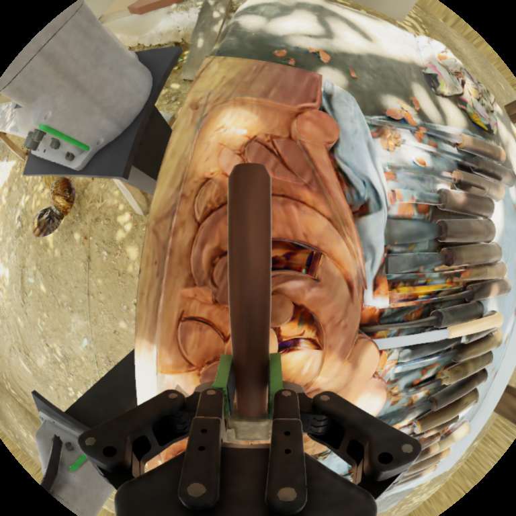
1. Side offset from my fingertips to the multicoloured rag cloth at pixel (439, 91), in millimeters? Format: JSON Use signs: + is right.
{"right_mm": 290}
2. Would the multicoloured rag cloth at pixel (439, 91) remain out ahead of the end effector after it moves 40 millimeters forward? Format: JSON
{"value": true}
